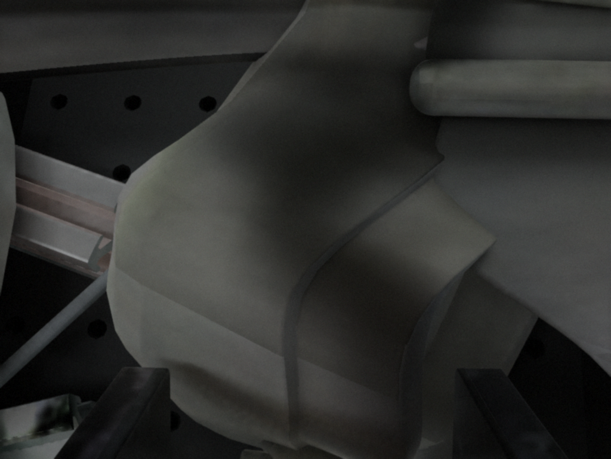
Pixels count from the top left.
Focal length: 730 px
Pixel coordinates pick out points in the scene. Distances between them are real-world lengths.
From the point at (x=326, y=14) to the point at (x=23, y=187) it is 123 mm.
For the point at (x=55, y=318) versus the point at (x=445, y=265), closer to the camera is the point at (x=445, y=265).
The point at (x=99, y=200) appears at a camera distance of 204 mm.
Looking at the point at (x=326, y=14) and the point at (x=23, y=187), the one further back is the point at (x=23, y=187).
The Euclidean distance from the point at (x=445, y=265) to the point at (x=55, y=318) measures 118 mm.
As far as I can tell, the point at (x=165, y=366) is 123 mm from the camera.
